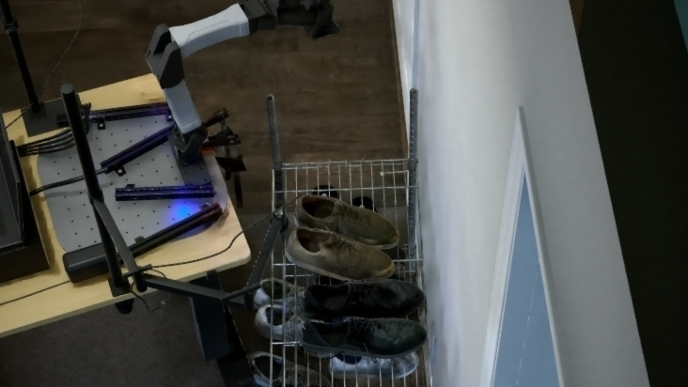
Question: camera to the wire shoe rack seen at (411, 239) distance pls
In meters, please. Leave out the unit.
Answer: 4.10

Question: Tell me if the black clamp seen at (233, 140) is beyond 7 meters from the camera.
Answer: No.

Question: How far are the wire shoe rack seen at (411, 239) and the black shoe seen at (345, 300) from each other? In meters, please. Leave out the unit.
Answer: 0.65

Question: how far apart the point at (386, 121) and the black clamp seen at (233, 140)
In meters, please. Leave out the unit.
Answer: 1.17

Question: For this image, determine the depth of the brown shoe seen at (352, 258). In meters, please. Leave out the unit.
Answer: 3.53

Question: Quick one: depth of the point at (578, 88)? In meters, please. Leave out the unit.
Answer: 1.52

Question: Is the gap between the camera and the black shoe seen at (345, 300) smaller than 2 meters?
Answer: No.

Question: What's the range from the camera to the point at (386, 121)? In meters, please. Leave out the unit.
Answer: 4.64

